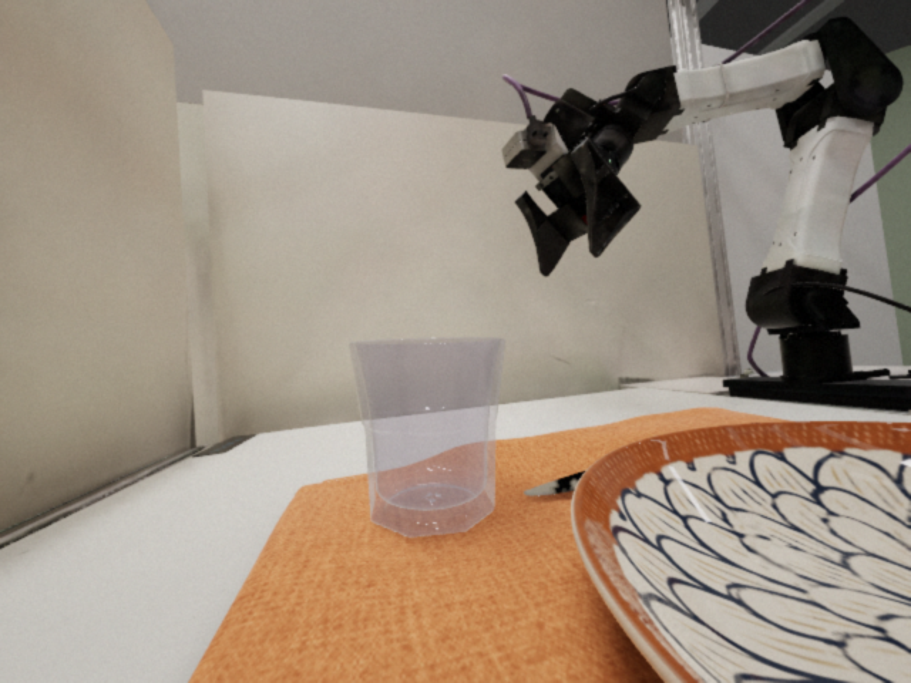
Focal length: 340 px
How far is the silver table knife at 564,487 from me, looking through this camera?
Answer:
Around 19.2 cm
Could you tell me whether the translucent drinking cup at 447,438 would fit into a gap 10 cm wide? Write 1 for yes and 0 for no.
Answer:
1
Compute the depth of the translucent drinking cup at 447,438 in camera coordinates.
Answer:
Around 15.5 cm
